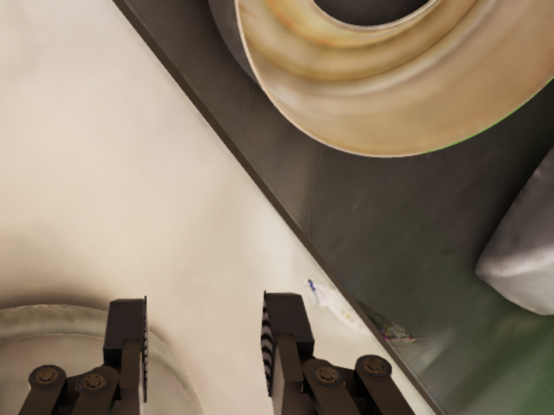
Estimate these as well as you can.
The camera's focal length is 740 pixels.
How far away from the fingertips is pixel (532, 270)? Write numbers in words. thirty-five centimetres
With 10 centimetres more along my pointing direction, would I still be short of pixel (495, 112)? yep
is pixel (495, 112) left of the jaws nope
